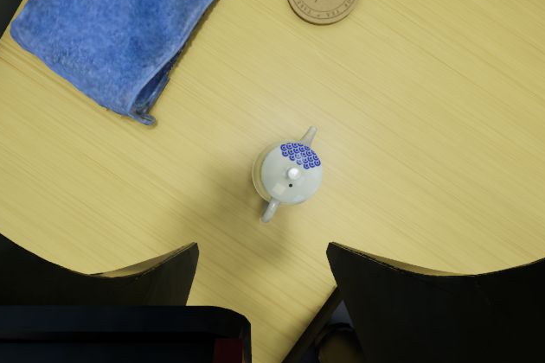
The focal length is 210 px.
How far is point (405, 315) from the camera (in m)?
0.073
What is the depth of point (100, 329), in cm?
2.1
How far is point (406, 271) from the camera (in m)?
0.073
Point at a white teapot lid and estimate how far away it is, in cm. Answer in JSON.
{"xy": [295, 175], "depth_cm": 20.0}
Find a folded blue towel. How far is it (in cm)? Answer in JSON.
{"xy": [84, 23], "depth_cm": 24.5}
